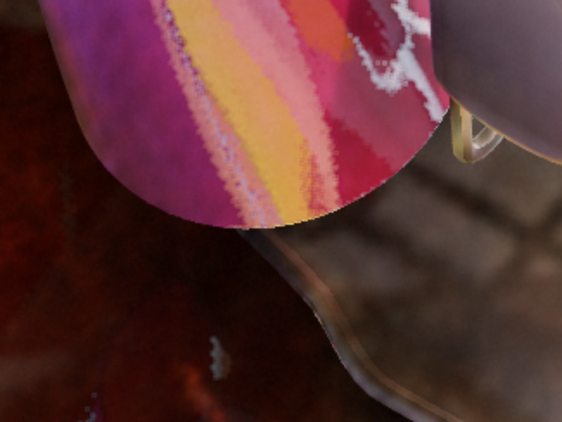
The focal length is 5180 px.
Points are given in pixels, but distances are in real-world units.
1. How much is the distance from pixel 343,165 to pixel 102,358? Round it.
9cm
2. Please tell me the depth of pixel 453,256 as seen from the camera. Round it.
97cm
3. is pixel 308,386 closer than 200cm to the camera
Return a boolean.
True
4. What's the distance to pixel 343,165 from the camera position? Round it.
92cm
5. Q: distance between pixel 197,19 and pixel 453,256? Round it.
12cm
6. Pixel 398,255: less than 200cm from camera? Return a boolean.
True
